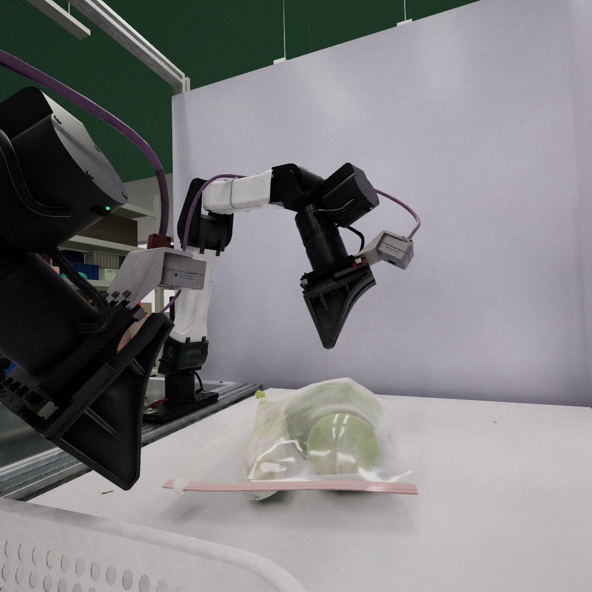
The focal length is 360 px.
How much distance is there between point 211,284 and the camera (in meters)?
0.76

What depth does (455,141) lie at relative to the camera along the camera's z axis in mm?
867

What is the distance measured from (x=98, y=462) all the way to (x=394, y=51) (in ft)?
3.52

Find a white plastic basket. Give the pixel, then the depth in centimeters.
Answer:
(100, 538), 20.8 centimeters

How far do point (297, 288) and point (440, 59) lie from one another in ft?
2.19

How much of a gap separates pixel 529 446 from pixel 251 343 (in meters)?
0.71

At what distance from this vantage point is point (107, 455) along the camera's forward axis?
24.9cm

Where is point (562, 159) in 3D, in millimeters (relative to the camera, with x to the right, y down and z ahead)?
(574, -295, 785)

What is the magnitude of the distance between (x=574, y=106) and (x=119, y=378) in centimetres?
99.2

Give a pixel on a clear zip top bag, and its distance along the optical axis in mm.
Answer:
[258, 462], 392 mm

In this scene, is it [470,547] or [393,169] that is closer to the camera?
[470,547]

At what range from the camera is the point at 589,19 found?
68.0cm

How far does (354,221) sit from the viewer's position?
0.53m

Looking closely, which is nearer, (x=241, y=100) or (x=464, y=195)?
(x=464, y=195)

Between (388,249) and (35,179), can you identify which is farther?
(388,249)

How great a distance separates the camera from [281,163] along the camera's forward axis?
104.0 centimetres

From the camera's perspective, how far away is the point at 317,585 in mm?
276

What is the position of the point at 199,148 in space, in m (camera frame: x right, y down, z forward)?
(-0.304, -0.464, 1.150)

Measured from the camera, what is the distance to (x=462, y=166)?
2.820 ft
